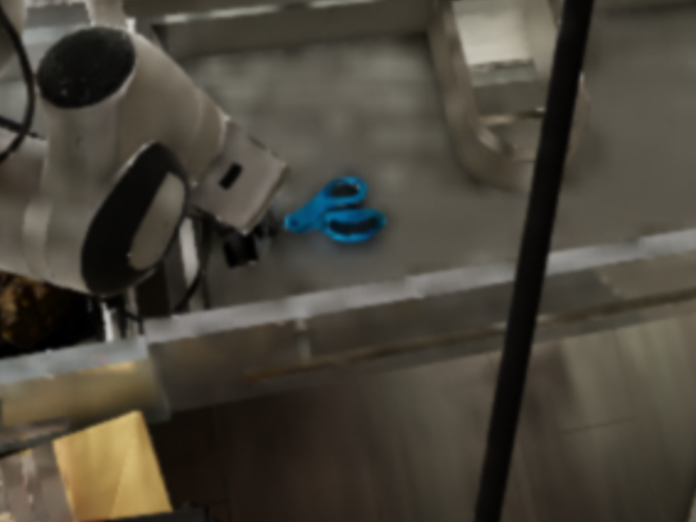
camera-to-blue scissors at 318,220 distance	1157 mm.
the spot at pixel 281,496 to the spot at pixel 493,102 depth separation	364 mm.
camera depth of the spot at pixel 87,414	1058 mm.
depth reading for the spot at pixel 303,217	1156 mm.
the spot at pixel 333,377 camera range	1149 mm.
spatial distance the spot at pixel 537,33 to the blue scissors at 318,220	311 mm.
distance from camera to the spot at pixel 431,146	1207 mm.
